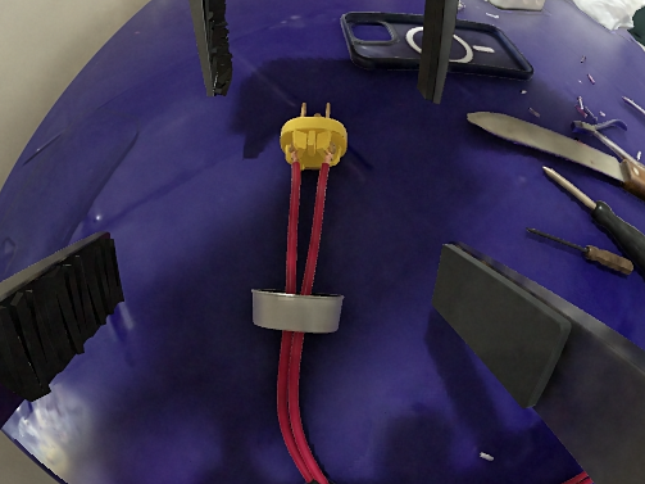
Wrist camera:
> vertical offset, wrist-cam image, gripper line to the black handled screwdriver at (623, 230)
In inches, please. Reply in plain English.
In the wrist camera image, the vertical offset of the black handled screwdriver at (623, 230) from the gripper's pointing line is 0.1 inches up.
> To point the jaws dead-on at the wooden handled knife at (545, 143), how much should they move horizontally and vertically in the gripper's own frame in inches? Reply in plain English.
Lining up the fingers on the wooden handled knife at (545, 143) means moving them 6.5 inches right and 1.8 inches up.
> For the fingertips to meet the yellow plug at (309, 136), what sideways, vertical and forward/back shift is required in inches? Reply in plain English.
The TCP reaches the yellow plug at (309, 136) after a tool-frame translation of 0.5 inches right, 1.5 inches up and 2.7 inches forward.
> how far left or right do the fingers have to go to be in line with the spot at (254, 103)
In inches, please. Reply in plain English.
Measured sideways from the fingers, the position of the spot at (254, 103) is 0.6 inches left.
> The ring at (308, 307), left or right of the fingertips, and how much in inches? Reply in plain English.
Compared with the fingertips, the ring at (308, 307) sits off to the side by 0.4 inches right.
